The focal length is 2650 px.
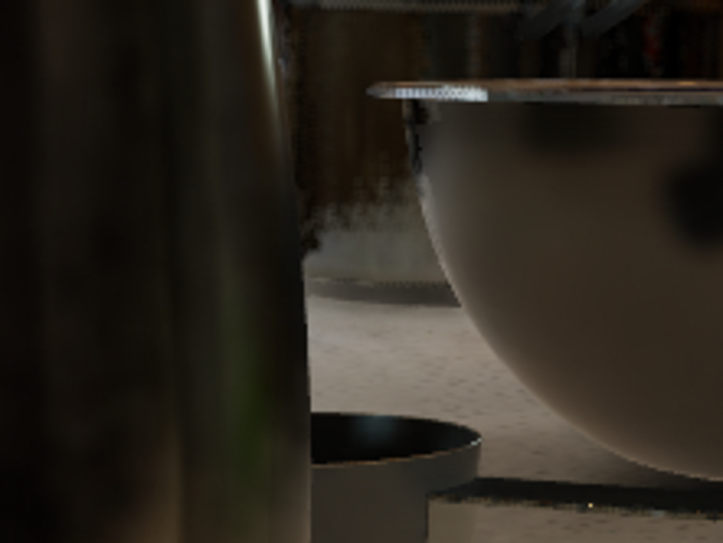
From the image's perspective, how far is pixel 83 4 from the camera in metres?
0.27

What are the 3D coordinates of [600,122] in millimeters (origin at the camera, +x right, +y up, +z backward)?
(42, 26, -467)

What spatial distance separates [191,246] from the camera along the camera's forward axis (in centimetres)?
27.4

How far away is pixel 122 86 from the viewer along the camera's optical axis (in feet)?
0.88

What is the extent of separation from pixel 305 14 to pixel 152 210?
648 millimetres

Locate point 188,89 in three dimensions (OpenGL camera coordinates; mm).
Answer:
(-18, 19, -275)

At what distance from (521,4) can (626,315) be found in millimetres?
403

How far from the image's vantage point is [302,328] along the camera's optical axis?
297mm

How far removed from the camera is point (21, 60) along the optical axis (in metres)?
0.26

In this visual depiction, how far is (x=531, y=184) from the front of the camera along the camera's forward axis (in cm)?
48.2

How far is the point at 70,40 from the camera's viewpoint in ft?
0.87

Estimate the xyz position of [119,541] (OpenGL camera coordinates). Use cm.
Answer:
(-2.4, -2.7, -26.9)

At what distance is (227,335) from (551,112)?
205mm

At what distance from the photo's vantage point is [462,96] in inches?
18.96

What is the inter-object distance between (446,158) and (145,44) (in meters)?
0.24

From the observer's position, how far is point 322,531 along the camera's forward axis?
0.37m
